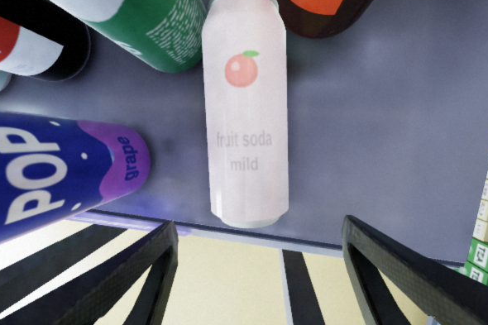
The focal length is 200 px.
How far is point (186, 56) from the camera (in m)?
0.146
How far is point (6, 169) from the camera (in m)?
0.078
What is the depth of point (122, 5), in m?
0.087
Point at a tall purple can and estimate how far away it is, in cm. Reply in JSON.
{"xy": [31, 174], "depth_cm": 8.6}
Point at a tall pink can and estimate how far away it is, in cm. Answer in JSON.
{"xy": [241, 88], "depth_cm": 11.3}
